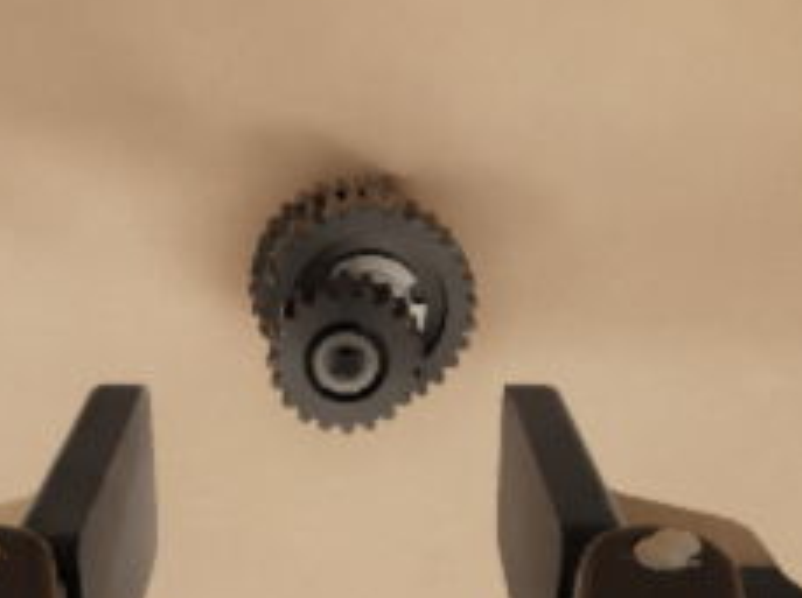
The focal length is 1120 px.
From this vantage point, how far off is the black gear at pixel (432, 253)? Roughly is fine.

Approx. 6 in

